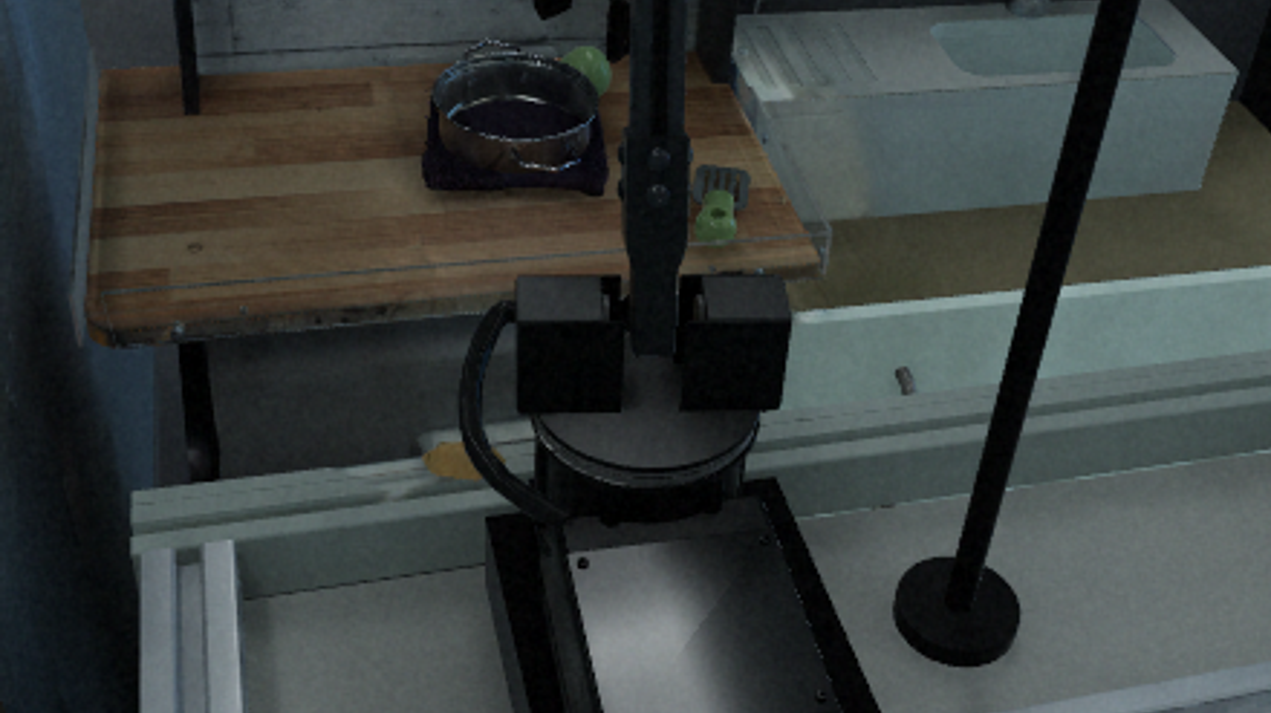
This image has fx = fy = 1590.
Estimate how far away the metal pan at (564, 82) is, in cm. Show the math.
Real size ≈ 9.7 cm
Edges: (433, 85), (589, 137)
Size in pixels = √((589 - 433)² + (137 - 85)²) = 164 px
Distance = focal length · real size / size in pixels = 1590 · 9.7 / 164 = 94.0 cm
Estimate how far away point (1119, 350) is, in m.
1.07
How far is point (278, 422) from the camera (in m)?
0.89
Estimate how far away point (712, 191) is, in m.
0.91
